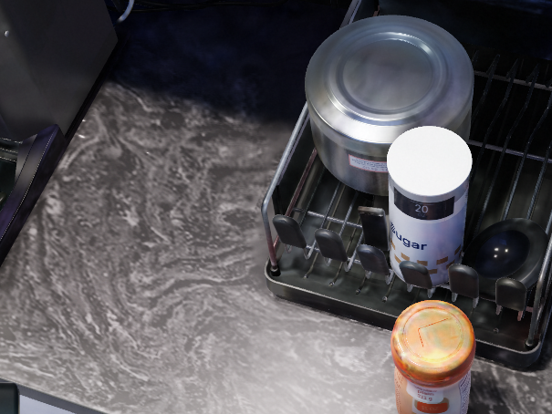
Checking: how far is the spot at pixel <406, 407> from my camera right now?
A: 0.261 metres
B: 0.651 metres
C: 0.413 metres
D: 1.027 metres
Answer: D: 1.027 metres
The spot at pixel <463, 69> or the spot at pixel <73, 67>, farther from camera?
A: the spot at pixel <73, 67>
B: the spot at pixel <463, 69>
Answer: A: the spot at pixel <73, 67>
So how far away from us is the spot at pixel <374, 92> in this picture?
A: 0.292 metres
B: 0.547 metres
C: 1.930 metres
D: 1.028 metres
Answer: D: 1.028 metres
how far apart the spot at pixel <406, 407> and the spot at pixel <374, 92>
A: 0.304 metres
B: 0.162 metres
Answer: A: 0.304 metres
camera to the spot at pixel <369, 383> distance pls
A: 0.589 metres
B: 1.115 metres
Answer: B: 1.115 metres
Quick one: depth of the spot at pixel <303, 383>?
A: 1.123 metres
B: 0.613 metres
Answer: A: 1.123 metres
Please tell me the depth of the spot at pixel <328, 310> as seen from the camera.
A: 1.855 metres
B: 1.158 metres
Answer: B: 1.158 metres
